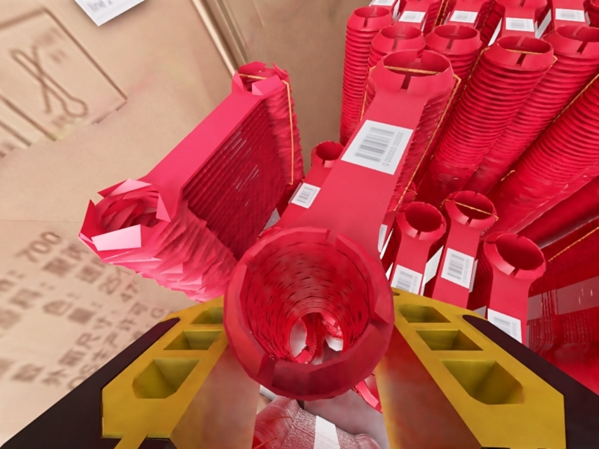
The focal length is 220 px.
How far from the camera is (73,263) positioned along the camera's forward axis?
18.1 cm

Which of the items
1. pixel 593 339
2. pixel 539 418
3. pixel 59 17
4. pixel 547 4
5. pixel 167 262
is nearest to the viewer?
pixel 539 418

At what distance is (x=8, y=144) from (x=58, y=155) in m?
0.023

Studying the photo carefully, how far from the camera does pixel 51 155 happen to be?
0.161m

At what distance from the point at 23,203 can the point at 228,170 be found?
0.157m

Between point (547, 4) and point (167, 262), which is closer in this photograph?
point (167, 262)

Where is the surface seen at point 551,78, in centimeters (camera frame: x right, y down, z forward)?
(16.6, -9.6, 14.7)

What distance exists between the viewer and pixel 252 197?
0.152 meters

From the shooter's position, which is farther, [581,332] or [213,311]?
[581,332]

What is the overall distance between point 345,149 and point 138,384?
0.082 metres

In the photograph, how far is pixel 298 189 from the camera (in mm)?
201

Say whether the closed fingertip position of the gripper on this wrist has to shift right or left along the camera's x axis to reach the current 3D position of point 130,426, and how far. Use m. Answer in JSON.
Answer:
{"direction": "left", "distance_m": 0.034}

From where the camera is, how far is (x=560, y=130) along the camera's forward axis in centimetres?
15.7

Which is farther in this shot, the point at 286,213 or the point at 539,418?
the point at 286,213

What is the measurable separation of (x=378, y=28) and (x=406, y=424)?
23.5 cm

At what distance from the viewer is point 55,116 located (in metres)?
0.158

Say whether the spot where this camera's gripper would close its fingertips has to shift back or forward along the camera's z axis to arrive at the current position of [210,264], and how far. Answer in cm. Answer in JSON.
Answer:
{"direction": "forward", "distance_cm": 2.0}

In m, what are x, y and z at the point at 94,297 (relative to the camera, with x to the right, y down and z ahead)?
(-0.179, 0.064, 0.194)

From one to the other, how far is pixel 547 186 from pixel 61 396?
0.438m

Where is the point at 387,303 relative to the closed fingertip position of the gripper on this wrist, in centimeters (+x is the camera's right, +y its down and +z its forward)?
(1.1, -1.3, -5.0)

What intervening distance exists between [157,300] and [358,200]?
25.5cm

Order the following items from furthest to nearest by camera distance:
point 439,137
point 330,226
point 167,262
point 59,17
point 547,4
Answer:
point 439,137
point 547,4
point 59,17
point 167,262
point 330,226

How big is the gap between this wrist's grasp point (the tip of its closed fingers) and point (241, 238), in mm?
78

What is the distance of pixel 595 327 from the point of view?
0.174 m

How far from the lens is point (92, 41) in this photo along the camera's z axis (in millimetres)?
164

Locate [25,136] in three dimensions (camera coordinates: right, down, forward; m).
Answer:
(-0.185, -0.059, 0.150)

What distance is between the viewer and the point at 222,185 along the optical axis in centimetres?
12.4
